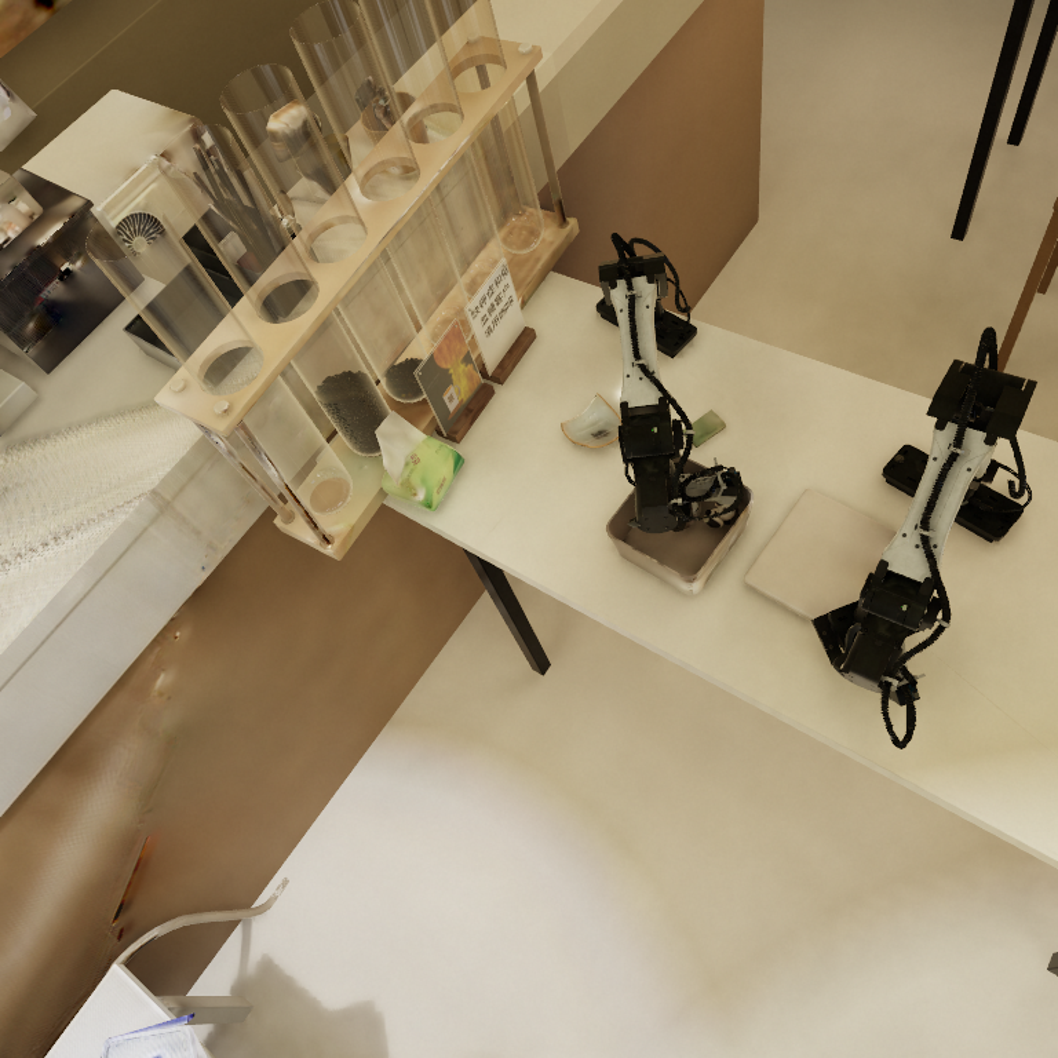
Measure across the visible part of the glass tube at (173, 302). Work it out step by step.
Actual size: about 9.9 cm
Endpoints: (147, 325), (207, 274)
Size in pixels = sqrt((207 - 147)^2 + (325 - 274)^2) = 79 px
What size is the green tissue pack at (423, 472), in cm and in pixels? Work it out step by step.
Actual size: about 14.8 cm
Endpoints: (380, 446), (449, 488)
Size in pixels = sqrt((449 - 380)^2 + (488 - 446)^2) = 81 px
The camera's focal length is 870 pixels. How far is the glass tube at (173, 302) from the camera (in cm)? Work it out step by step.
Depth = focal length * actual size / size in pixels = 870 * 9.9 / 79 = 109.0 cm
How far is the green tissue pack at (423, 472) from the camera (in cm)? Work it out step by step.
Depth = focal length * actual size / size in pixels = 870 * 14.8 / 81 = 159.0 cm
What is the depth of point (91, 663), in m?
1.459
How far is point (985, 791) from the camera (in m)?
1.154
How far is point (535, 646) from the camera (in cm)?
225.4
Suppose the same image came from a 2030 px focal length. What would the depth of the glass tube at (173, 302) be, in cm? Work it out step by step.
Depth = focal length * actual size / size in pixels = 2030 * 9.9 / 79 = 254.4 cm
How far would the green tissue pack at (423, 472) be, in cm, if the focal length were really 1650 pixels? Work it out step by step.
Depth = focal length * actual size / size in pixels = 1650 * 14.8 / 81 = 301.5 cm
